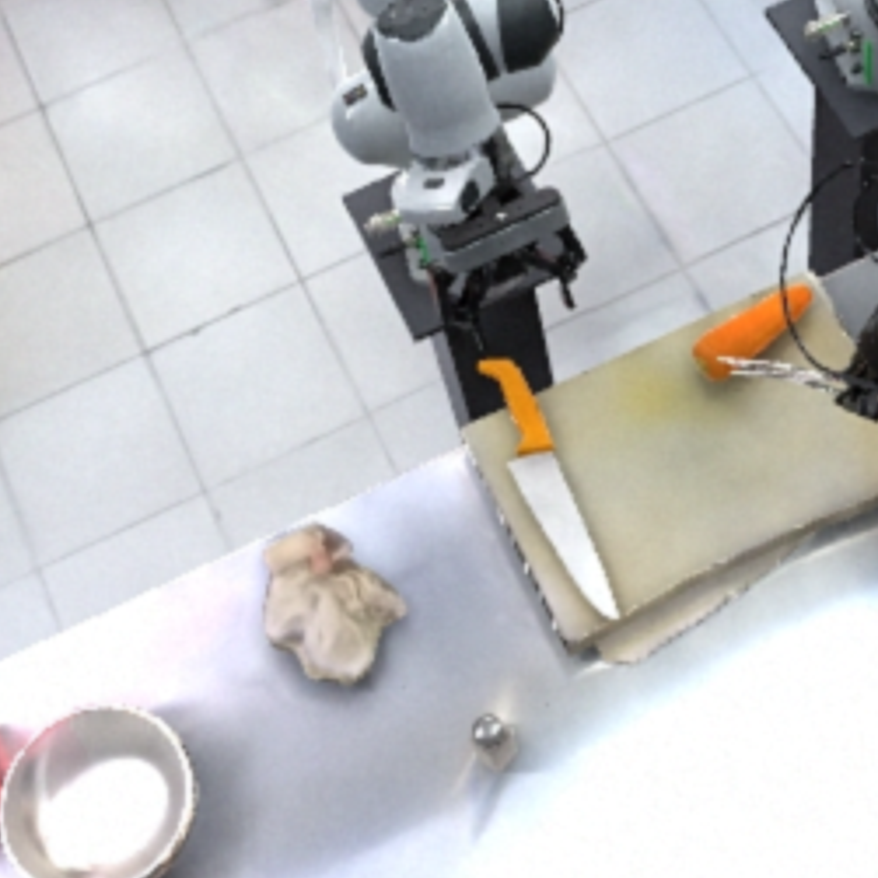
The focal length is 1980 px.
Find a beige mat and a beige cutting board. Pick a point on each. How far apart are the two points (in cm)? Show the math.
Beige mat: pixel (711, 599), depth ≈ 220.9 cm
Beige cutting board: pixel (676, 487), depth ≈ 224.6 cm
Offset in the image plane ≈ 12.7 cm
Depth offset = 224.6 - 220.9 = 3.7 cm
Straight-line distance = √(offset in the image plane² + depth offset²) = √(12.7² + 3.7²) = 13.2 cm
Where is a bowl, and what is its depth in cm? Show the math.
Pixel: (57, 802)
Opposite edges: (14, 761), (176, 842)
Size in the image = √((176 - 14)² + (842 - 761)²) = 181 px
True size ≈ 19.8 cm
Distance from the camera = focal length × true size / size in the image = 1980 × 19.8 / 181 = 216.6 cm
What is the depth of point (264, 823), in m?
2.145
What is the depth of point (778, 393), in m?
2.290
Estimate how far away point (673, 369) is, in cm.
232.2
